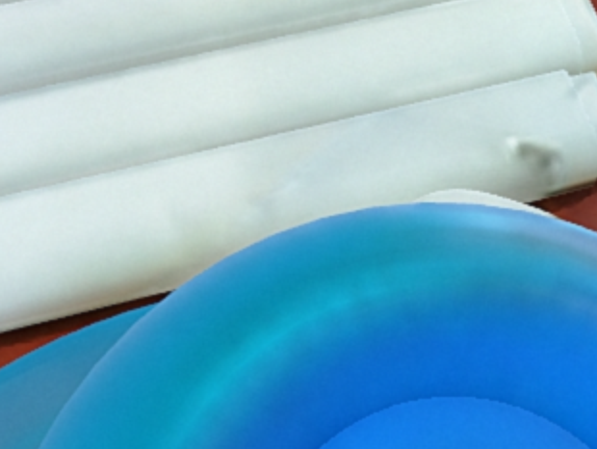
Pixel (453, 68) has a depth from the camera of 369 mm.
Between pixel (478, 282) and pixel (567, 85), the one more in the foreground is pixel (478, 282).
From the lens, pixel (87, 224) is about 343 mm away.
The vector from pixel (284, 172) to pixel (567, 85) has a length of 84 mm.
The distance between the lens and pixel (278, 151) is 354 mm.
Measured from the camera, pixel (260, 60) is 370 mm away.
